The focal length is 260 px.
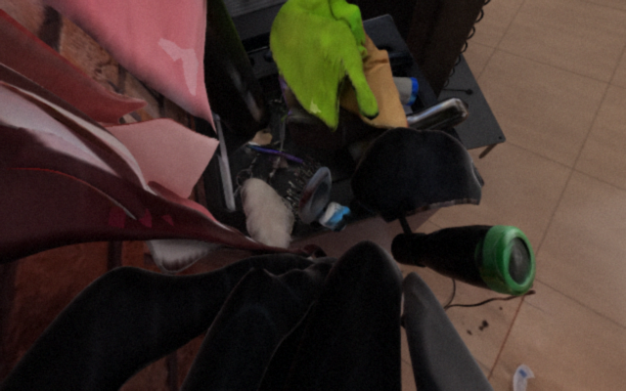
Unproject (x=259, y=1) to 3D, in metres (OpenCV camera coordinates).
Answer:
(-0.100, -0.363, 0.488)

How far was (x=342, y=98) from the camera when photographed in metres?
0.334

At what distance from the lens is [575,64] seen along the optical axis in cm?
143.8

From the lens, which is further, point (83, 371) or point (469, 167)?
point (469, 167)

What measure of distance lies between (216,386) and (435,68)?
1063mm

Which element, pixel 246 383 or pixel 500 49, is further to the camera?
pixel 500 49

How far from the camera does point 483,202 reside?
123.4cm

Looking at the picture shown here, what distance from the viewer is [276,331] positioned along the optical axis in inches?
3.25

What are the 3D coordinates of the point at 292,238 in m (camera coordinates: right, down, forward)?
(-0.026, 0.057, 0.344)

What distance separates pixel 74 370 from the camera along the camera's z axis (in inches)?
2.56

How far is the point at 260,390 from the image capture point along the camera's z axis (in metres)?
0.155

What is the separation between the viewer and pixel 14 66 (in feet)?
0.483

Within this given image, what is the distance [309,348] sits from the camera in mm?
102

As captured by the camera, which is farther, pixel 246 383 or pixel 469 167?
pixel 469 167

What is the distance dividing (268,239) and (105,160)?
0.599 feet

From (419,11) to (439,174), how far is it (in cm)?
80.6

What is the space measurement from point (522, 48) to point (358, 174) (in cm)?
189.0
